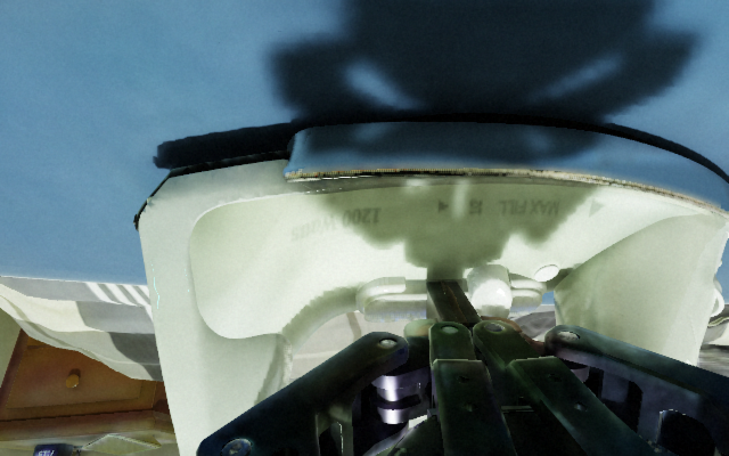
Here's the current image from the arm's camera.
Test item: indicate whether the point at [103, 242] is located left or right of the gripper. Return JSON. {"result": "left"}
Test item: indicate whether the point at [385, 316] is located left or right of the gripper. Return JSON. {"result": "left"}
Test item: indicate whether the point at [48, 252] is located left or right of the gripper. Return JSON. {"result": "left"}
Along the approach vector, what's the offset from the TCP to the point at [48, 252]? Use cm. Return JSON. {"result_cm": 7.0}
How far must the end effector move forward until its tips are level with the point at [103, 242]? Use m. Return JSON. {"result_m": 0.065}
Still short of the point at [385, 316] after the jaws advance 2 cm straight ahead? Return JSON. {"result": false}
